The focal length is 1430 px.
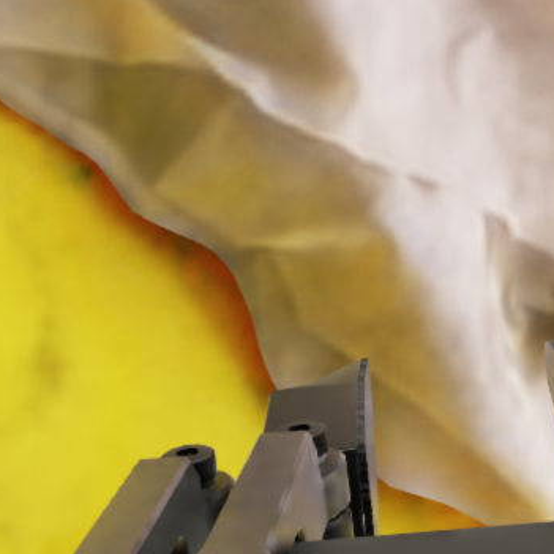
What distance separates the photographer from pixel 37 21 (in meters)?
0.250

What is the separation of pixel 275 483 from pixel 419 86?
0.385 feet

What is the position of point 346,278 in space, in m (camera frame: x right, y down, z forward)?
(0.012, 0.000, 0.239)

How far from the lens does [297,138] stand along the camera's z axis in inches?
8.97

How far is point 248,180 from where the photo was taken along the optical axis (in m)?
0.234

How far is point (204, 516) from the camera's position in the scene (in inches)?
6.20

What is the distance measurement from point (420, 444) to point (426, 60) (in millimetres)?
66

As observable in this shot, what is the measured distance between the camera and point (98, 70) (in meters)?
0.252

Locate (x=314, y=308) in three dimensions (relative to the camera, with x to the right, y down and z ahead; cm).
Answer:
(0.7, 0.5, 24.6)

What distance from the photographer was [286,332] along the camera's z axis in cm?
25.1

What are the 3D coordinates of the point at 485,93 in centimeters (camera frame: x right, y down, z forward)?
(3.7, -3.2, 25.1)

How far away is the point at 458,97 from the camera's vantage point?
24.8 cm

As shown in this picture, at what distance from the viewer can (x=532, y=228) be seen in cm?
26.4

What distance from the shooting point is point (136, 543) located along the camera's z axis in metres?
0.133
